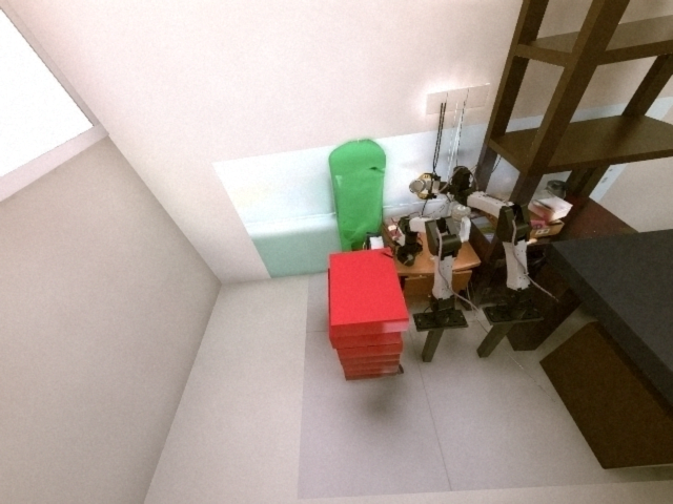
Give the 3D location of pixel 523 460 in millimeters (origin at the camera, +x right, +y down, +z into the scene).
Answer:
(791, 884, 1038)

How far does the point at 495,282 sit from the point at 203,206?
1702 millimetres

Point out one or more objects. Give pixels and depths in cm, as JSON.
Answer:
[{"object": "tall green panel", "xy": [368, 164], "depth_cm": 122.0}]

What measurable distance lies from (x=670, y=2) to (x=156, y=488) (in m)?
2.858

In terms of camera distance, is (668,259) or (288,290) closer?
(668,259)

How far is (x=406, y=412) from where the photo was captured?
1.208 m

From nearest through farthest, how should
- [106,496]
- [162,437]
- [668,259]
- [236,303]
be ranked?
[668,259], [106,496], [162,437], [236,303]

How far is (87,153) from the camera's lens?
102.9cm

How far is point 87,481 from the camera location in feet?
2.936

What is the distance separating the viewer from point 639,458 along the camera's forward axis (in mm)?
844

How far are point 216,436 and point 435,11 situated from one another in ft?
6.795

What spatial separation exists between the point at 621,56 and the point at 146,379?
6.856 feet

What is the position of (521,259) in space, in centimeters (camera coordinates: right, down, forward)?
(68.0, 2.9, 90.3)

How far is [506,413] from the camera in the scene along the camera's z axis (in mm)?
1155

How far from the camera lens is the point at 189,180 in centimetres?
130.5

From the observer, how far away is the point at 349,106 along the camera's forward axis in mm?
1085

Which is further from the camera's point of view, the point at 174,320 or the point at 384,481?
the point at 174,320

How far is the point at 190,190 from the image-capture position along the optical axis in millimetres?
1349
